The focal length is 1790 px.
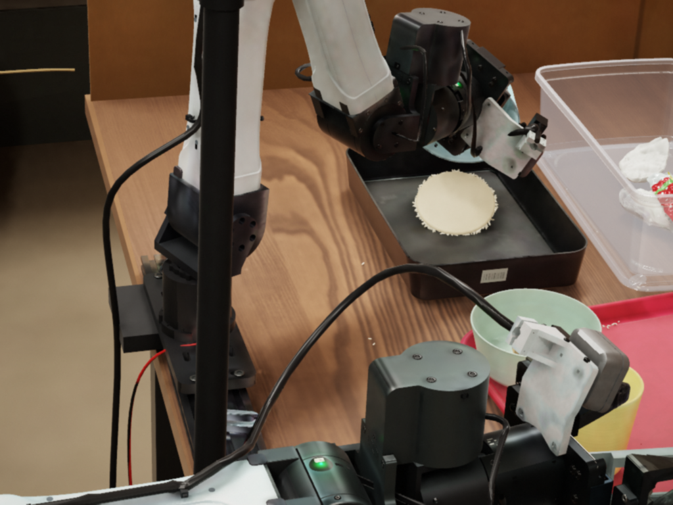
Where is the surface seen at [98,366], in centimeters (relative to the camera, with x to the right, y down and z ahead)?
(-40.2, 19.2, 301.9)

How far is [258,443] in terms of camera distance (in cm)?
151.5

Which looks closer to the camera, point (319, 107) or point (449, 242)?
point (319, 107)

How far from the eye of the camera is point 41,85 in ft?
12.05

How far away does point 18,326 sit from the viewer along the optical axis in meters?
3.12

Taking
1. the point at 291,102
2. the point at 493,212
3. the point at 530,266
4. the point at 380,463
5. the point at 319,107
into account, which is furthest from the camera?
the point at 291,102

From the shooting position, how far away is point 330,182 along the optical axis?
6.482 ft

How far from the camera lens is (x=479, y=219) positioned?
1.88 metres

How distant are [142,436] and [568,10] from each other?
41.29 inches

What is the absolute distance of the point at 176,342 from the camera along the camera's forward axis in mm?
1606

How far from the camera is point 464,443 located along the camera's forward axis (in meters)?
1.10

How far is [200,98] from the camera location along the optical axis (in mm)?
1520

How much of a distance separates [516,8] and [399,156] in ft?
1.12

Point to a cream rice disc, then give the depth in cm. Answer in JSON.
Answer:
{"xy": [435, 199], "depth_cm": 189.7}

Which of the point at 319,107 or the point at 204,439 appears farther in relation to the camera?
the point at 319,107

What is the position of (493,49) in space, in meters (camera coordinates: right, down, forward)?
(0.196, -0.252, 2.228)

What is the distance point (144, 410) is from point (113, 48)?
3.105 ft

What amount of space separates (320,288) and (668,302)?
13.45 inches
